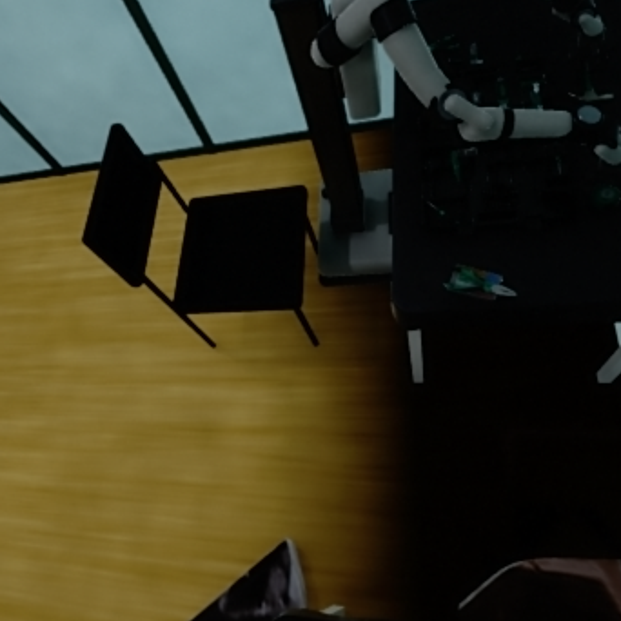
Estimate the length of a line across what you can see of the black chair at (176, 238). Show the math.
Physical span ≈ 72.8 cm
Opposite edges: (89, 209), (302, 281)
Apparent span = √((302 - 89)² + (281 - 209)²) = 225 px
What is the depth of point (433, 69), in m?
1.123
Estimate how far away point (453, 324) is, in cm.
138.2
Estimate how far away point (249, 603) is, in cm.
174.0
